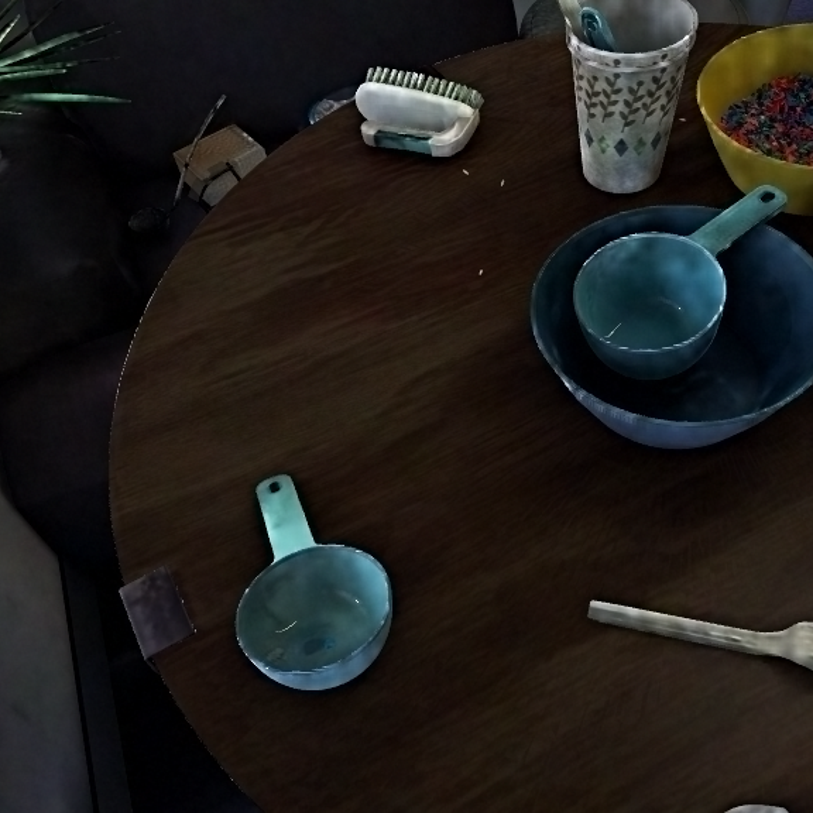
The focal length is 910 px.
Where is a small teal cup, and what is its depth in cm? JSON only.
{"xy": [301, 634], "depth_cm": 49.3}
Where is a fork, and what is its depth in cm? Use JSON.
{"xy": [810, 648], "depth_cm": 45.4}
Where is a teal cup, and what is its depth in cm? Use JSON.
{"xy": [679, 302], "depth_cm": 59.7}
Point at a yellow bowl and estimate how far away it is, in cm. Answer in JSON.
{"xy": [809, 48], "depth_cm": 70.1}
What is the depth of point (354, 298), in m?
0.65
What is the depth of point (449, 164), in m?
0.74
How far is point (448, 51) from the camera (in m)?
1.95
